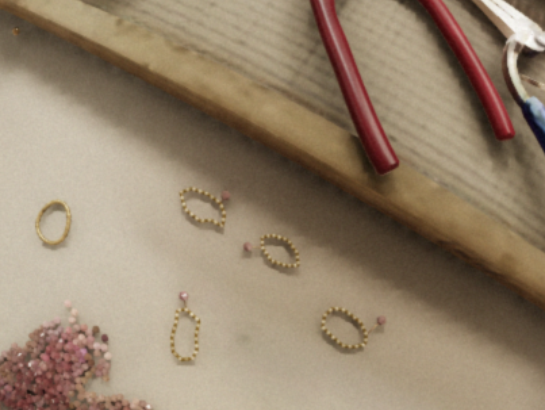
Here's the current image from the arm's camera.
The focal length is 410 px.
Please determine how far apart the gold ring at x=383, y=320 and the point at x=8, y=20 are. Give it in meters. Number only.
0.207

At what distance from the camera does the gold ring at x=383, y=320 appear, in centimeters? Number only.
13.0

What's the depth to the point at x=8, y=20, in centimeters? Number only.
15.4

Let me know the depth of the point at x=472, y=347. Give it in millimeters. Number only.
131

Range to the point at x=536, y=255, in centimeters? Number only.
11.3

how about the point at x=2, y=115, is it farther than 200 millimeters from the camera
No.

